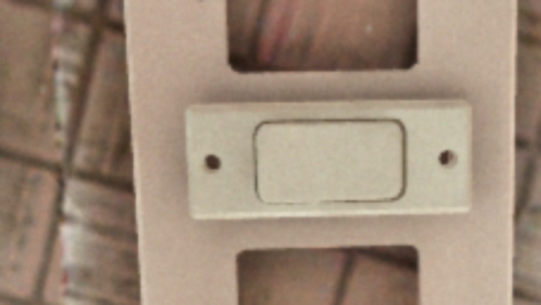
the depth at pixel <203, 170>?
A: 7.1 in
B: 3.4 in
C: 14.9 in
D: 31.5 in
A
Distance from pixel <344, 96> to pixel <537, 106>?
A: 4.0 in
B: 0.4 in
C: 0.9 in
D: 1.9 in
D
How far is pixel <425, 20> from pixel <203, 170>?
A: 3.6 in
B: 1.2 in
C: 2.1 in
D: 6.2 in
C
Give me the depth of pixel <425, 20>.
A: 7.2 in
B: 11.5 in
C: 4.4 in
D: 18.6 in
A
